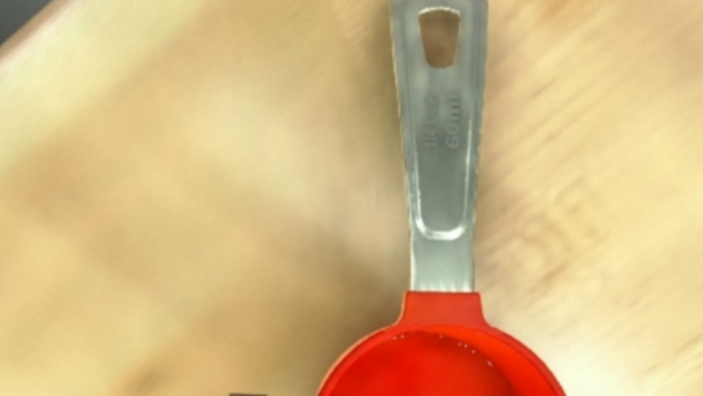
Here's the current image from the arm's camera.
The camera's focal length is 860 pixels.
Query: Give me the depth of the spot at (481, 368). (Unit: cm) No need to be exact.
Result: The camera is 20cm from the spot at (481, 368).
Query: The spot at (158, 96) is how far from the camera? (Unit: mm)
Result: It's 189mm away.
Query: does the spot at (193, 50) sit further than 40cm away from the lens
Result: No
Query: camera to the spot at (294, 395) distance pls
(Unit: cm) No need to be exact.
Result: Maybe 20cm.
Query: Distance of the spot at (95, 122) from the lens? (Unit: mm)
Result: Depth: 190mm.
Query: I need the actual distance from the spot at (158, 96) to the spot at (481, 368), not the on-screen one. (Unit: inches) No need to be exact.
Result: The distance is about 4in.
